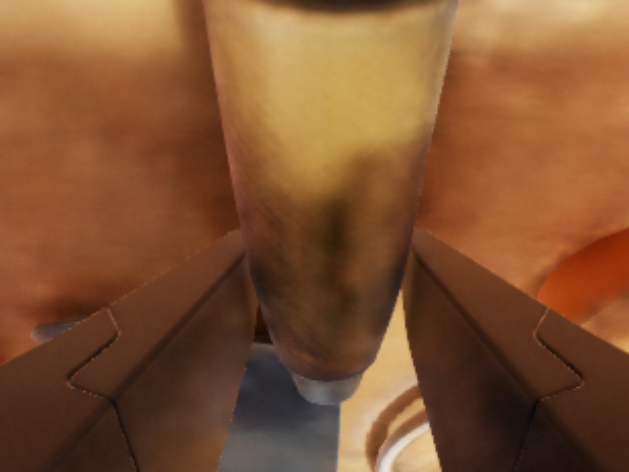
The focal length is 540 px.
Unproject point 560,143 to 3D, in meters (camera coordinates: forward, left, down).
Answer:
(0.095, -0.044, -0.017)

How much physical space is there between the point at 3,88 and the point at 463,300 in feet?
0.264

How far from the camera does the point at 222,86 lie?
0.060 meters

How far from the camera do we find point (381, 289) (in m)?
0.084

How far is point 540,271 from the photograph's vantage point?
122 millimetres

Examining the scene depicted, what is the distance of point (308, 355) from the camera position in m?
0.097

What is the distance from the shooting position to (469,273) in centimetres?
7.4

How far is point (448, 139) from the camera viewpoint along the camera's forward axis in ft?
0.311

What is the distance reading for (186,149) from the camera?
0.099 m

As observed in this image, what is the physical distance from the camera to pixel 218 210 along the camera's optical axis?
0.111m

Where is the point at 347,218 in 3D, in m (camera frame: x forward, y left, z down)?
(0.069, -0.004, -0.002)

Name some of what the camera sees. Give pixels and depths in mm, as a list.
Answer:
- cleaver (300, 110): 57 mm

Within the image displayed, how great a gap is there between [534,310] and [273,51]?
0.041 metres

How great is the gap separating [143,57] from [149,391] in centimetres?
5.4

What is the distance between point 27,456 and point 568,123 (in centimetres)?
8.9
